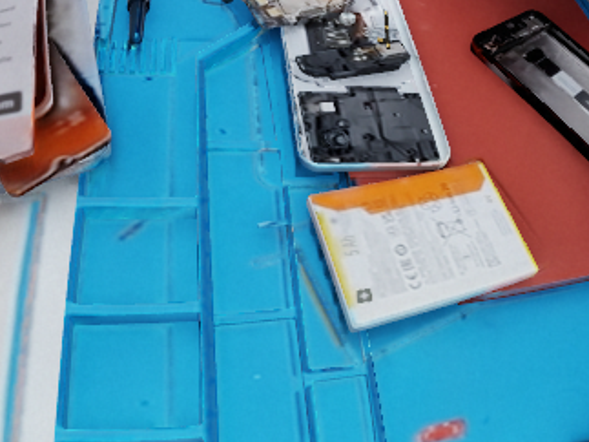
Looking at point (382, 6) and point (578, 360), the one further back is point (382, 6).
The distance between the camera and point (283, 384) comes out to 23.5 centimetres.
Looking at point (507, 148) and point (103, 271), the one further back is point (507, 148).
Looking through the camera, point (55, 28) is about 30.1 centimetres away.
From the viewpoint of this photo, point (433, 284) is 25.0 centimetres away.
